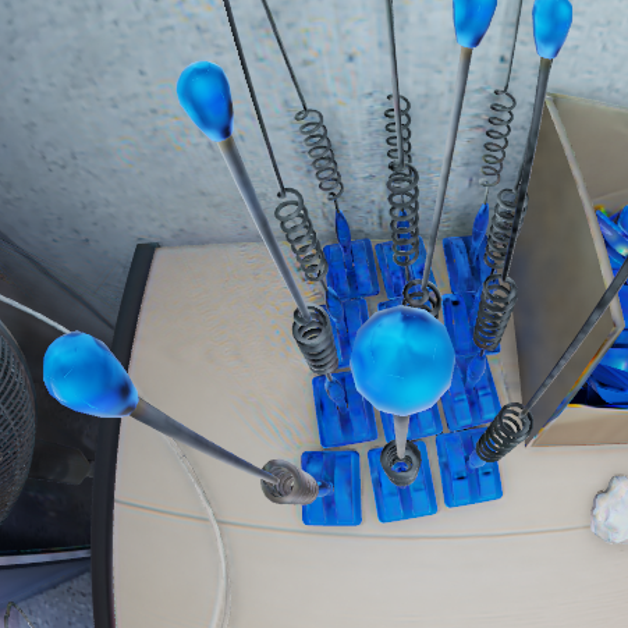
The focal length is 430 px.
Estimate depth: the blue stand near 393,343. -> 0.021 meters
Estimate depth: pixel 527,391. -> 0.216 meters
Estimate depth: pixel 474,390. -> 0.232 meters
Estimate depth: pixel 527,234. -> 0.208 meters
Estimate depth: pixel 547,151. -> 0.163 meters
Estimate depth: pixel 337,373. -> 0.254 meters
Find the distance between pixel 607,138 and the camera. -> 0.169 meters
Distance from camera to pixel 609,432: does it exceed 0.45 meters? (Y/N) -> N
